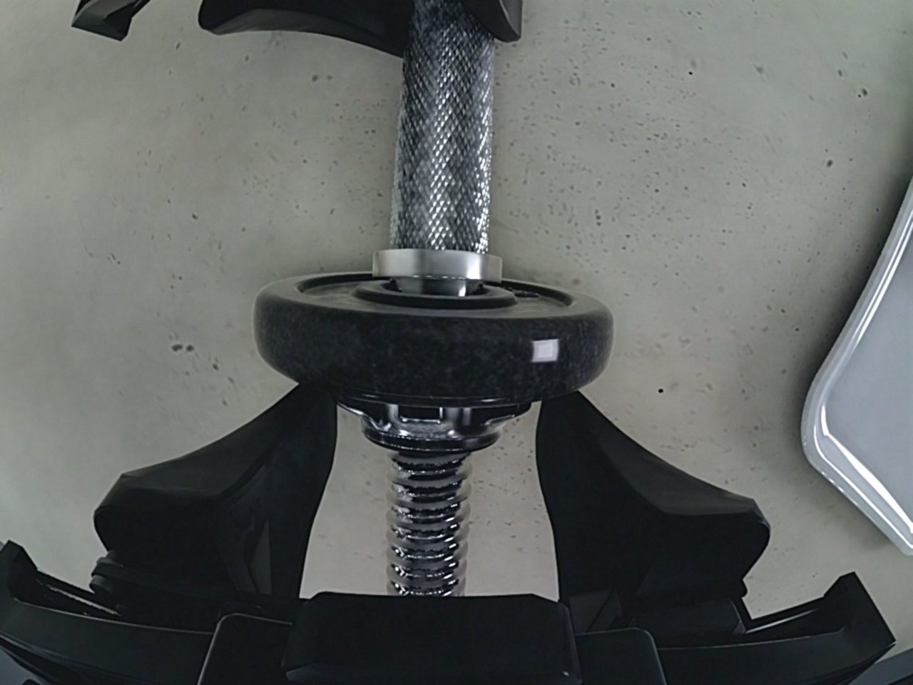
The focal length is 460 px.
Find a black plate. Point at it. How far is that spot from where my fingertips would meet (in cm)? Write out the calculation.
Where the fingertips would meet: at (438, 405), depth: about 12.4 cm
Black plate: at (348, 355), depth: about 7.7 cm
Ahead = object depth - fingertip depth = 7.7 - 12.4 = -4.7 cm
Right of the fingertips: about -1.4 cm
Down from the fingertips: about -1.5 cm
Straight-line distance = sqrt(ahead^2 + right^2 + down^2) = sqrt((-4.7)^2 + (-1.4)^2 + (-1.5)^2) = 5.1 cm
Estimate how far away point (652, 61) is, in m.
0.14
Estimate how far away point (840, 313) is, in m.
0.15
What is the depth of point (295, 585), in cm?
8.6
